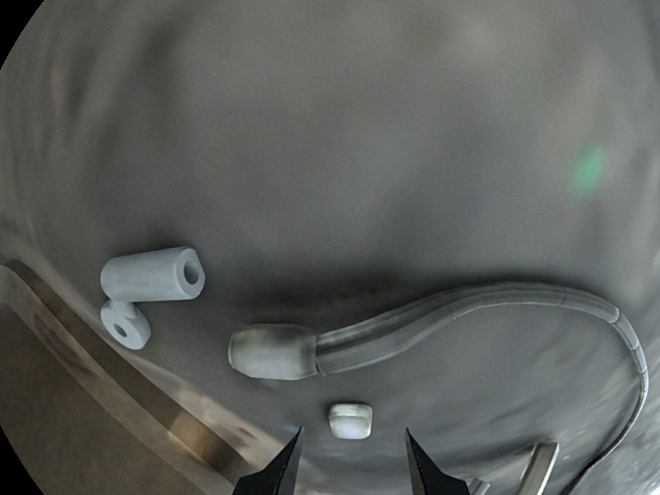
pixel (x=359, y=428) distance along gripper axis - 1 centimetre.
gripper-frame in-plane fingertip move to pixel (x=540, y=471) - Shift 13 centimetres to the right and 9 centimetres down.
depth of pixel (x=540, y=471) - 12 centimetres.
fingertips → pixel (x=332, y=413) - 1 centimetre.
